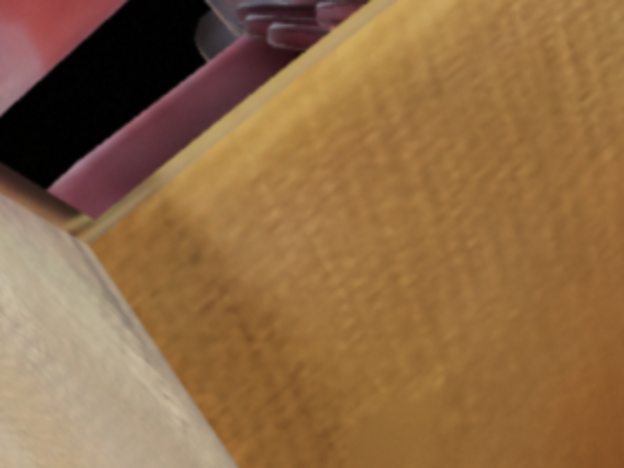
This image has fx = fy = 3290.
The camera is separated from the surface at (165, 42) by 35.3 centimetres.
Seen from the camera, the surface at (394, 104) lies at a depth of 25.8 centimetres.
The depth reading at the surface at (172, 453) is 28.6 centimetres.
